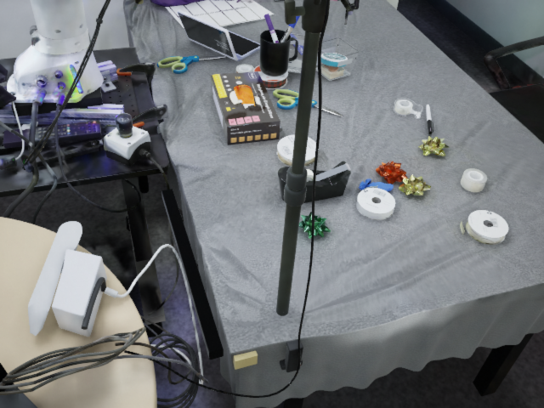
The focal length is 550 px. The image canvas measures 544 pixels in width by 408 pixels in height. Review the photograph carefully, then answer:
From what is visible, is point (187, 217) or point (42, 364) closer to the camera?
point (42, 364)

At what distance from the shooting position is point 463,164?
1.32 meters

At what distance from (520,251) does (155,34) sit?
1.24 meters

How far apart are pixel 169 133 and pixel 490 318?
0.84 meters

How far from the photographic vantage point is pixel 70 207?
216.8cm

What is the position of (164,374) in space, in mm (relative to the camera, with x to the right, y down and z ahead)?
(-327, 519, 1662)

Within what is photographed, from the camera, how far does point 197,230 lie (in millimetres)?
1115

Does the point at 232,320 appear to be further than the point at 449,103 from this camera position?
No

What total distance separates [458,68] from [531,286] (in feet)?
2.78

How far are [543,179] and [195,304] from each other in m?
0.87

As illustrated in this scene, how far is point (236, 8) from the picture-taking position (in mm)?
1896

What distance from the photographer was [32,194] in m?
2.21

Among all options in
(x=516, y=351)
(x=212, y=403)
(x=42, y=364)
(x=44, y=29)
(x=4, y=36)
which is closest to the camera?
(x=42, y=364)

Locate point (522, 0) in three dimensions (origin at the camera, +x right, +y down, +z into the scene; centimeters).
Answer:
(137.1, -111.5, 299.0)

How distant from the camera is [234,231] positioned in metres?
1.12

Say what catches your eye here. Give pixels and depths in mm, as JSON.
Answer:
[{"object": "black tape dispenser", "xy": [332, 186], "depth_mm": 1180}, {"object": "black glove box", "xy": [235, 118], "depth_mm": 1320}, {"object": "white ribbon spool", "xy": [369, 205], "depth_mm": 1168}, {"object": "clear container", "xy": [351, 54], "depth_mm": 1542}, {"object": "black mug", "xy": [269, 52], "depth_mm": 1469}]

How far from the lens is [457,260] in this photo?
42.80 inches

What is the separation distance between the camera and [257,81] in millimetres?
1446
